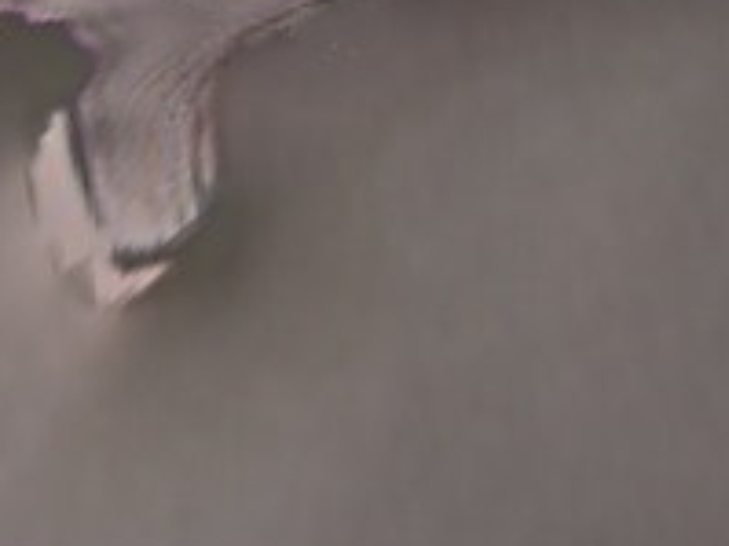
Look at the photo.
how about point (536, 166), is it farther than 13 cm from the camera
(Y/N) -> Y
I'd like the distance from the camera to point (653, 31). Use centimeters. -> 18.3
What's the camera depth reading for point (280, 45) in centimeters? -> 18.6
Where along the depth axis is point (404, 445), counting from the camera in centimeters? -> 17.4
